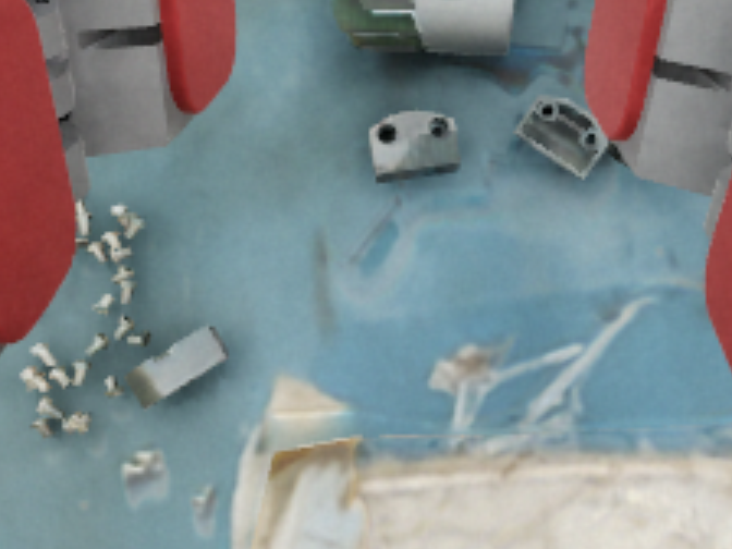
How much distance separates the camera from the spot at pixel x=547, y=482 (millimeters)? 185 mm
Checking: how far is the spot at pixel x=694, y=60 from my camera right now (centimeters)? 9.7 cm
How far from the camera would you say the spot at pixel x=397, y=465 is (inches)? 7.2 in
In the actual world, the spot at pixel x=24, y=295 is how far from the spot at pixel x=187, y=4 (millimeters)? 56 mm
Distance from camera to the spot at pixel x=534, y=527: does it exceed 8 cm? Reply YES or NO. YES
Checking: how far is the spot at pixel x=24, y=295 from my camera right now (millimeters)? 71 mm
